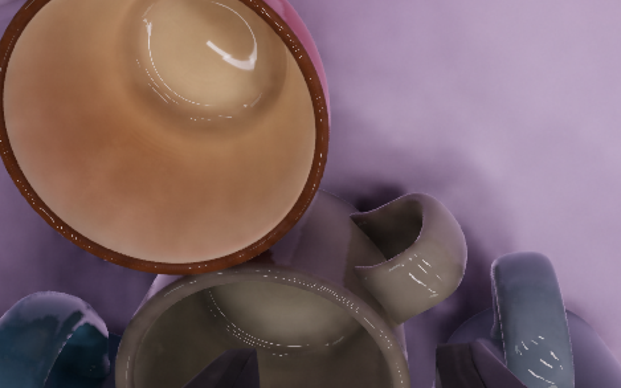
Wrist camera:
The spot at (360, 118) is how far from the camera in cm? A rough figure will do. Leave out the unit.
23
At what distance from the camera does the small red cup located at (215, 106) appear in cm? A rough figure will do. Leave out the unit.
23
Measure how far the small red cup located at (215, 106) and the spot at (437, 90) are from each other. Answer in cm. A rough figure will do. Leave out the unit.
6
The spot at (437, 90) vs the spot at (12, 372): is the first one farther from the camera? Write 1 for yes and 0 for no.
1
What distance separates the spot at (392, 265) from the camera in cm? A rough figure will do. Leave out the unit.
20
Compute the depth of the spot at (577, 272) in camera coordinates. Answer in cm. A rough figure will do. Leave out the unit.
25
